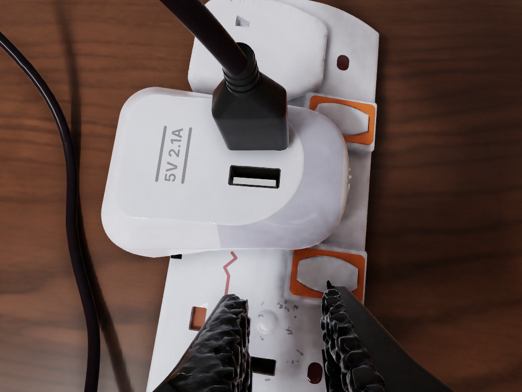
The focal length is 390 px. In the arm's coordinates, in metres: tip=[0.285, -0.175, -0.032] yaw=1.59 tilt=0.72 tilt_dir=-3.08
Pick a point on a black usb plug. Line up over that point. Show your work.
Black usb plug: at (255, 116)
Where the gripper would land: (284, 306)
Gap right in the picture ≈ -0.003 m
Gap up in the picture ≈ 0.040 m
Picture right, in the arm's axes = (cos(yaw), sin(yaw)) = (cos(1.59), sin(1.59)) = (-0.019, 1.000)
Picture up, in the arm's axes = (-sin(yaw), cos(yaw)) = (-1.000, -0.019)
Move = gap right × picture right + gap up × picture up = -0.003 × (-0.019, 1.000) + 0.040 × (-1.000, -0.019) = (-0.040, -0.004) m
New position = tip + move = (0.285, -0.175) + (-0.040, -0.004) = (0.245, -0.179) m
Length of the move = √((-0.040)² + (-0.004)²) = 0.040 m
Lined up to begin with (within 0.02 m)? 0.040 ≥ 0.02, so no
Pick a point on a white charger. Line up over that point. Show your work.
White charger: at (146, 198)
Where the gripper would land: (284, 306)
Gap right in the picture ≈ -0.033 m
Gap up in the picture ≈ 0.030 m
Picture right, in the arm's axes = (cos(yaw), sin(yaw)) = (cos(1.59), sin(1.59)) = (-0.019, 1.000)
Picture up, in the arm's axes = (-sin(yaw), cos(yaw)) = (-1.000, -0.019)
Move = gap right × picture right + gap up × picture up = -0.033 × (-0.019, 1.000) + 0.030 × (-1.000, -0.019) = (-0.029, -0.034) m
New position = tip + move = (0.285, -0.175) + (-0.029, -0.034) = (0.256, -0.209) m
Length of the move = √((-0.029)² + (-0.034)²) = 0.045 m
Lined up to begin with (within 0.02 m)? 0.045 ≥ 0.02, so no
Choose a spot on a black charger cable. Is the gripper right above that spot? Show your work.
Black charger cable: at (93, 380)
Where the gripper would land: (284, 306)
Gap right in the picture ≈ -0.068 m
Gap up in the picture ≈ -0.023 m
Picture right, in the arm's axes = (cos(yaw), sin(yaw)) = (cos(1.59), sin(1.59)) = (-0.019, 1.000)
Picture up, in the arm's axes = (-sin(yaw), cos(yaw)) = (-1.000, -0.019)
Move = gap right × picture right + gap up × picture up = -0.068 × (-0.019, 1.000) + (-0.023) × (-1.000, -0.019) = (0.024, -0.068) m
New position = tip + move = (0.285, -0.175) + (0.024, -0.068) = (0.309, -0.243) m
Length of the move = √(0.024² + (-0.068)²) = 0.072 m
Lined up (within 0.02 m)? 0.072 ≥ 0.02, so no
